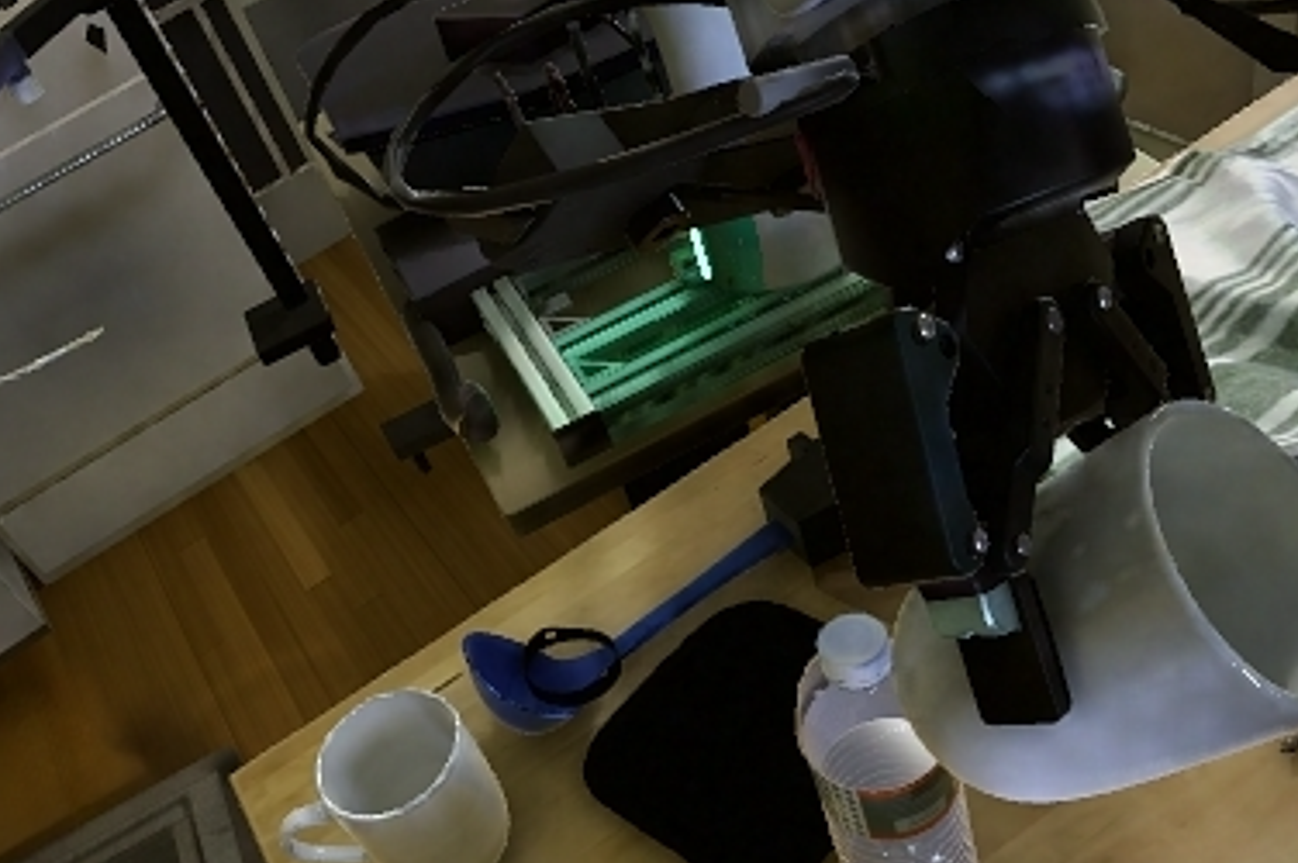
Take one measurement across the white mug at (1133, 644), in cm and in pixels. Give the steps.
True size ~ 7.9 cm
Edges: (1073, 463), (1176, 772)
Size in the image = sqrt((1176 - 1073)**2 + (772 - 463)**2) = 326 px
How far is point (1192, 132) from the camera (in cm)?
179.8
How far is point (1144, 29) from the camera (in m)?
1.764
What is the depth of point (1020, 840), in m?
0.640
